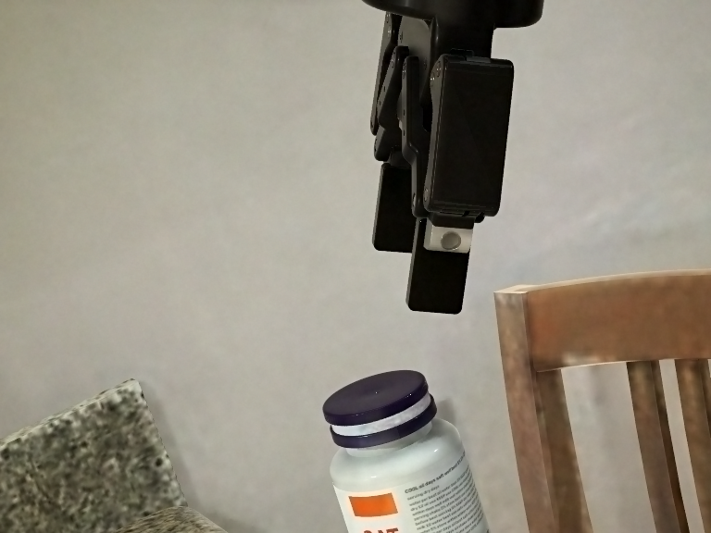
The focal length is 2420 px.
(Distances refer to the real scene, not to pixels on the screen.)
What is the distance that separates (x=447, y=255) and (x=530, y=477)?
102.5cm

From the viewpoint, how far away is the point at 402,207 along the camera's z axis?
1032mm

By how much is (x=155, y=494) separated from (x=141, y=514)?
1.9 cm

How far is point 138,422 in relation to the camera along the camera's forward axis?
75.07 inches

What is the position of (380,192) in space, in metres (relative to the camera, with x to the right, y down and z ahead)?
(0.010, -0.031, 1.030)

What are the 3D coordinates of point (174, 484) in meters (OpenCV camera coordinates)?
(-0.144, 0.173, 1.926)

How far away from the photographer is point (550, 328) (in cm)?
190.5

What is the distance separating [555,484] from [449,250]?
3.378 feet

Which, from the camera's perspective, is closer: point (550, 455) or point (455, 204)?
point (455, 204)

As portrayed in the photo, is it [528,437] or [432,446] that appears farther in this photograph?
[528,437]

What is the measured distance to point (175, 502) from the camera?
75.94 inches

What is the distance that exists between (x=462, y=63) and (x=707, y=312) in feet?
3.058

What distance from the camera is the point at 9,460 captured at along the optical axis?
1.868m

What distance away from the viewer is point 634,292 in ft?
6.065

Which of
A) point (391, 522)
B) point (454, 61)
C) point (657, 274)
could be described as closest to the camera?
point (391, 522)

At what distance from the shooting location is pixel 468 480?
86.1 cm

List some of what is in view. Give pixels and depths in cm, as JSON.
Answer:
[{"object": "wooden chair", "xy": [563, 319], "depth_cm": 189.6}]

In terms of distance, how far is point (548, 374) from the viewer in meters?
1.931
